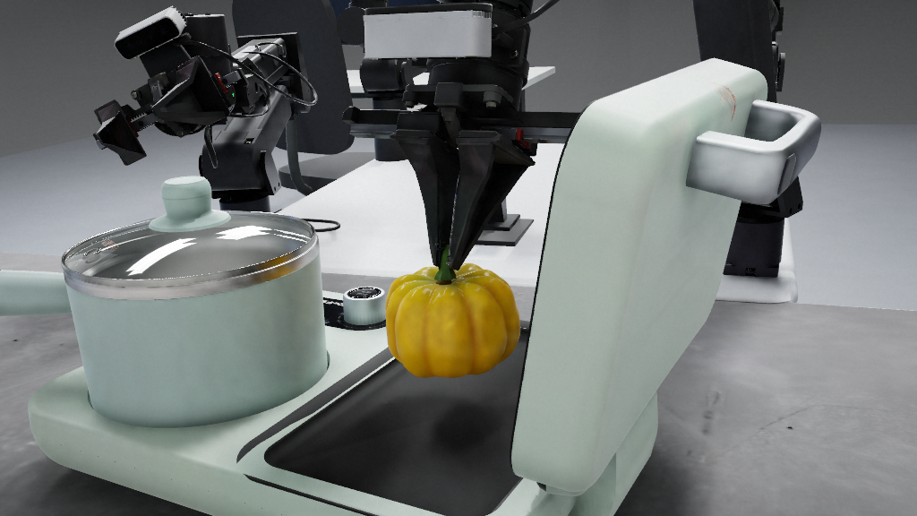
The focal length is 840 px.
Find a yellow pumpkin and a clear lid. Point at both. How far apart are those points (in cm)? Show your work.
Yellow pumpkin: at (449, 317), depth ≈ 47.6 cm
Clear lid: at (189, 257), depth ≈ 48.8 cm
Offset across the image ≈ 15.4 cm
Depth offset = 48.8 - 47.6 = 1.2 cm
Distance = sqrt(offset across the image^2 + depth offset^2) = sqrt(15.4^2 + 1.2^2) = 15.4 cm
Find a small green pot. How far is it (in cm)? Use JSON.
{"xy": [138, 355], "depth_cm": 48.5}
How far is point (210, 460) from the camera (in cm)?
45.9
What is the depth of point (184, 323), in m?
0.478
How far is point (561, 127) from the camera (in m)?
0.485
